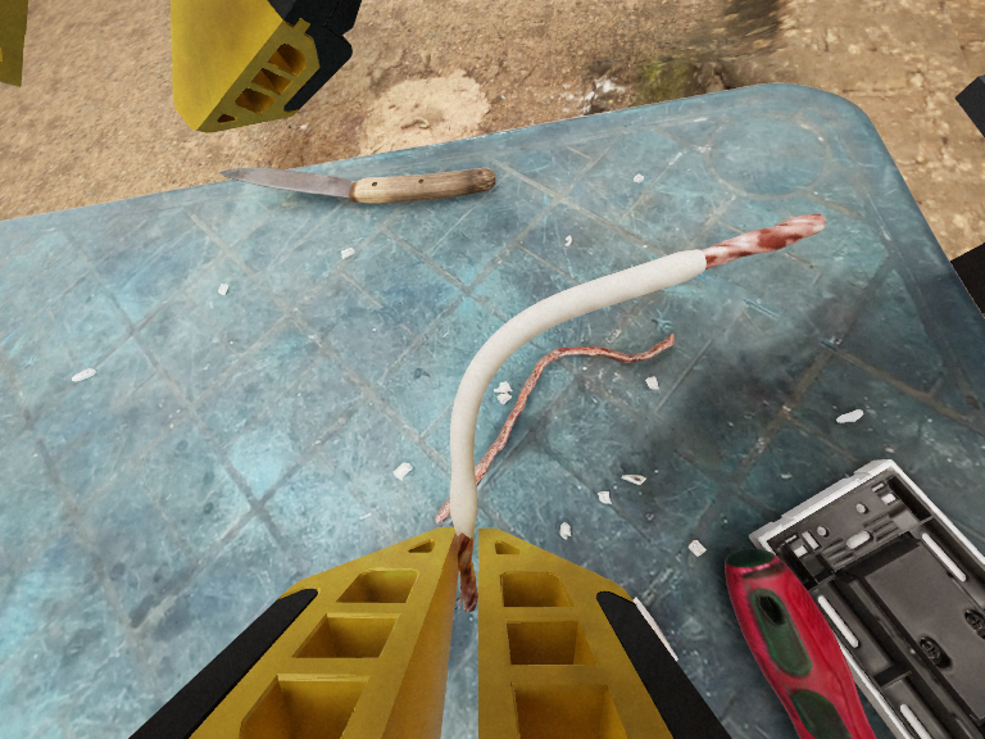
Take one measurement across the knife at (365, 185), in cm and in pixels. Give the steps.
Physical span: about 17.6 cm
Edge pixels: (258, 185), (493, 185)
Apparent span = 493 - 258 = 235 px
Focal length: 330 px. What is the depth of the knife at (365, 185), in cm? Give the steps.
Depth = focal length * physical span / apparent span = 330 * 17.6 / 235 = 24.7 cm
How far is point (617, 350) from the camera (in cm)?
19.0
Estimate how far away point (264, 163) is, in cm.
143.8
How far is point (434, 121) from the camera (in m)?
1.41
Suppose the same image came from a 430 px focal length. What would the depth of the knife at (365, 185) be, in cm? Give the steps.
Depth = focal length * physical span / apparent span = 430 * 17.6 / 235 = 32.2 cm
